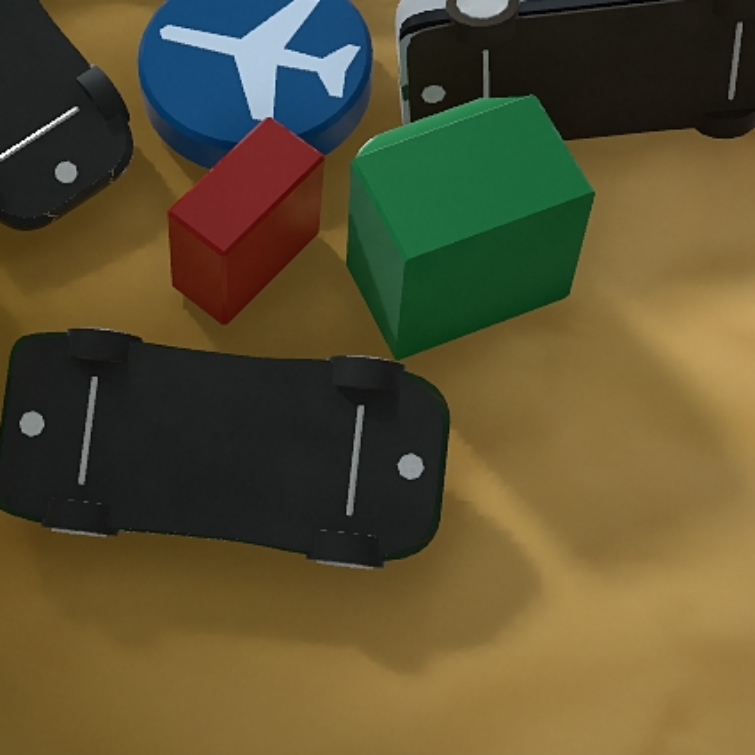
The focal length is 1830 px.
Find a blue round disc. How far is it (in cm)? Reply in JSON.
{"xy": [281, 41], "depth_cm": 31.0}
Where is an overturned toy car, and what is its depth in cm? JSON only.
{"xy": [125, 404], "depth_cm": 26.9}
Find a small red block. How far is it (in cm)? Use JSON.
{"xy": [219, 235], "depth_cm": 27.4}
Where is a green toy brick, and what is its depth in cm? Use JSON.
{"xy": [485, 242], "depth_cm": 26.6}
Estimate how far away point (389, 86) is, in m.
0.316
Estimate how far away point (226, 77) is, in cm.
30.7
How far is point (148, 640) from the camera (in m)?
0.268
